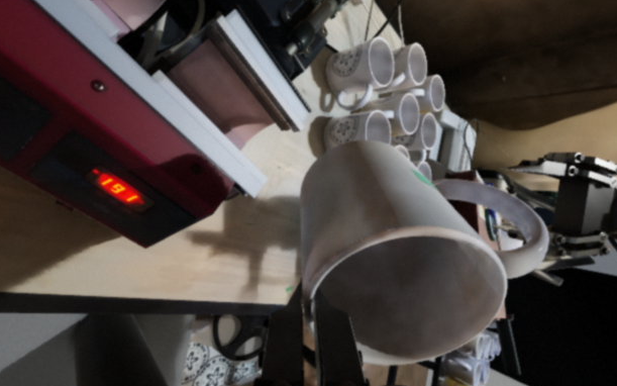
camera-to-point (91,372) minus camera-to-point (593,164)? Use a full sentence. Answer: How much farther point (91,372) is than point (593,164) from the camera: 24.1 centimeters.
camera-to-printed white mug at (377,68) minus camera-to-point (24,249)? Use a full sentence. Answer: How much farther the printed white mug at (377,68) is than point (24,249) from the camera: 27.0 centimeters.
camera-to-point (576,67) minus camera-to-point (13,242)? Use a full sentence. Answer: How much farther point (576,67) is than point (13,242) from the camera: 49.2 centimeters.
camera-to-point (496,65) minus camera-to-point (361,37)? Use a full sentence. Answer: How much farther point (496,65) is than point (361,37) from the camera: 29.9 centimeters.
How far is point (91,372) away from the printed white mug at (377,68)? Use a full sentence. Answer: Measured in 3D, the distance from point (91,372) to the printed white mug at (377,68) is 77.8 centimeters.
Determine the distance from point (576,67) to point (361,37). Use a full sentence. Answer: A straight line from point (576,67) to point (361,37) would be 62.4 centimeters long.
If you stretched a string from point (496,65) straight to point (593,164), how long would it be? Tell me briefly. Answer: The straight-line distance between point (496,65) and point (593,164) is 82.1 centimeters.
